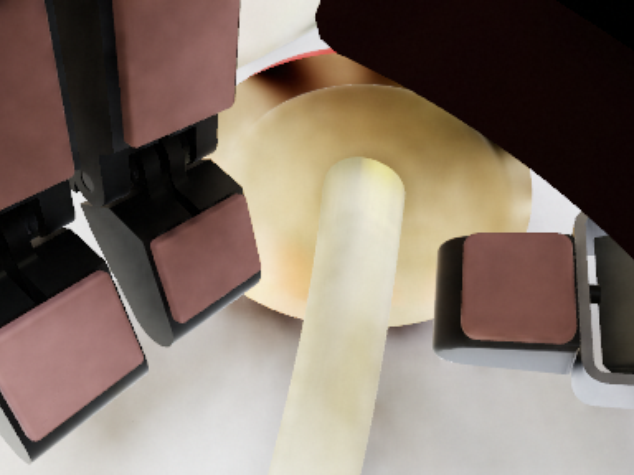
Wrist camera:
The depth of the spot at x=340, y=203 is 17.3 centimetres.
Of the spot at x=274, y=22 and the spot at x=492, y=88, the one nearer the lens is the spot at x=492, y=88.
Checking the spot at x=185, y=454 against the spot at x=61, y=304, the one with less depth is the spot at x=61, y=304.
The distance from the camera to the spot at x=70, y=399 is 10.2 centimetres.
The spot at x=210, y=399 appears at a camera distance of 19.9 centimetres.
